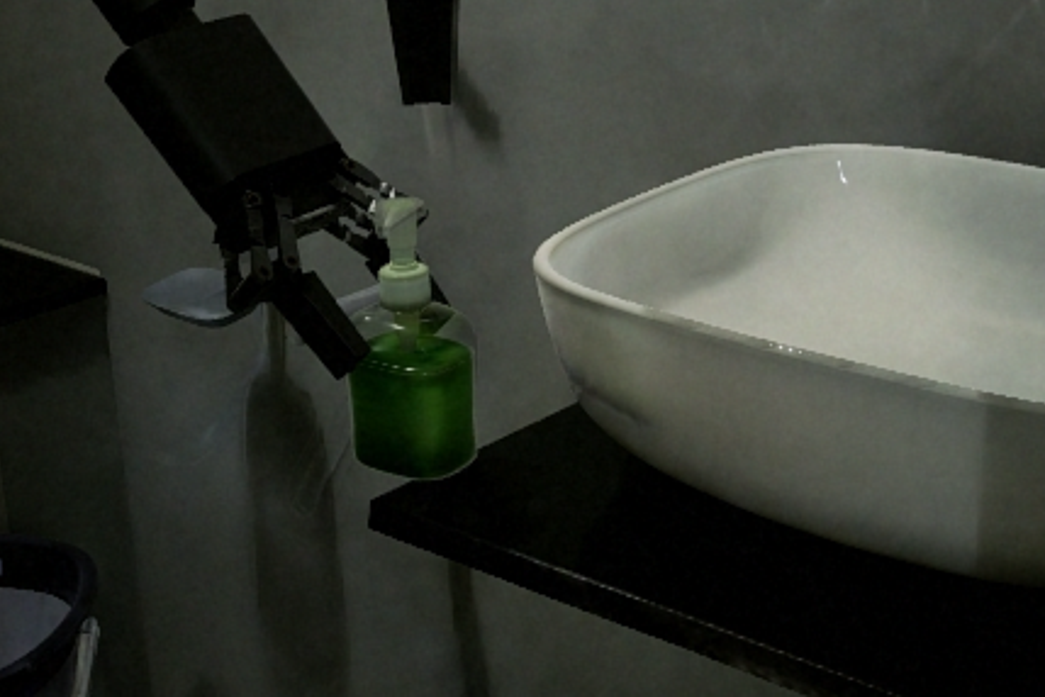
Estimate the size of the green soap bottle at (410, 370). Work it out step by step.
True span ≈ 9.0 cm
Edge pixels: (410, 311), (410, 480)
Apparent span = 480 - 311 = 169 px
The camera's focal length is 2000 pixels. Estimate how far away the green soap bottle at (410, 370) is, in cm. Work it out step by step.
Depth = focal length · true span / apparent span = 2000 · 9.0 / 169 = 106.5 cm
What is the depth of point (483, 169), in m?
1.644
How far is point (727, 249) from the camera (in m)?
1.238
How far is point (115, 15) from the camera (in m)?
1.097
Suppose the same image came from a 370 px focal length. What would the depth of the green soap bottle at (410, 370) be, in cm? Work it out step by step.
Depth = focal length · true span / apparent span = 370 · 9.0 / 169 = 19.7 cm
